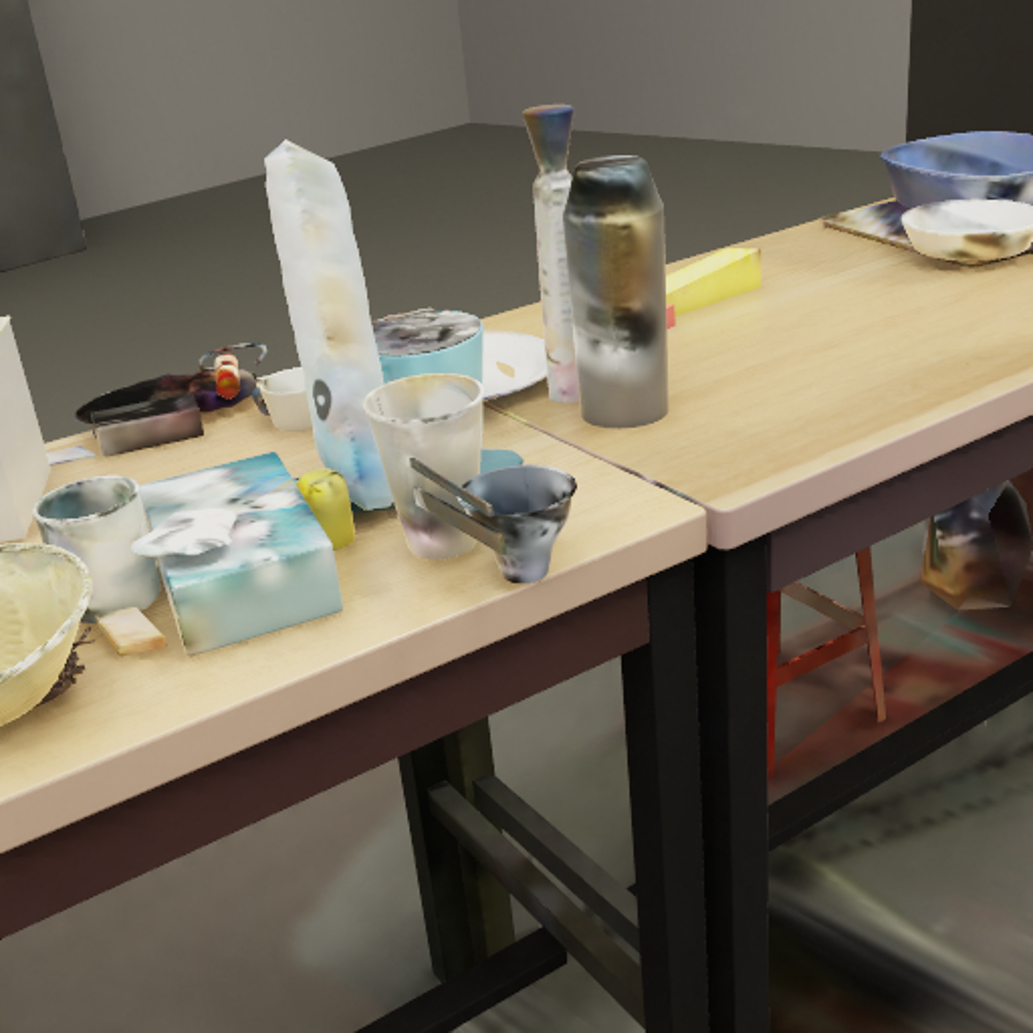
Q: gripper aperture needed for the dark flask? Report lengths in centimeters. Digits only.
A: 8.9
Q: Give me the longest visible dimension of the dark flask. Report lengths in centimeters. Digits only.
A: 24.9
